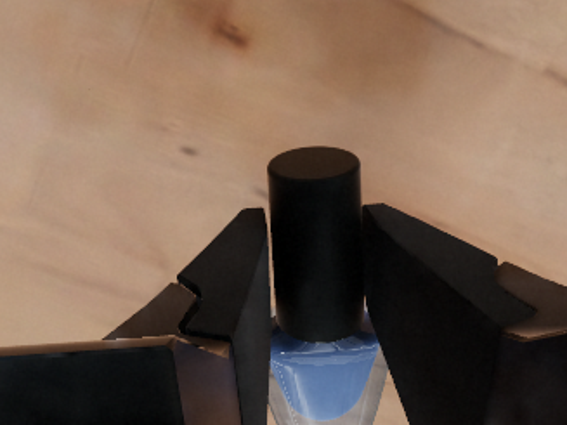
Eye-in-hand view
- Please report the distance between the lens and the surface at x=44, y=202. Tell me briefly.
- Around 15.3cm.
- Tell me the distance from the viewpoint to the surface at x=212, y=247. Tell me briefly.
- I'd say 8.7cm.
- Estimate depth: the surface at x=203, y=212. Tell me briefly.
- Looks like 16.1cm.
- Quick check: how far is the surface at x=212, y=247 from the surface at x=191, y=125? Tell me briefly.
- About 7.0cm apart.
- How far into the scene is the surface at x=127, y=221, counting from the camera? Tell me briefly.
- 15.9cm or so.
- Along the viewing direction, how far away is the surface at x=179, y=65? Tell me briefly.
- It's 14.2cm away.
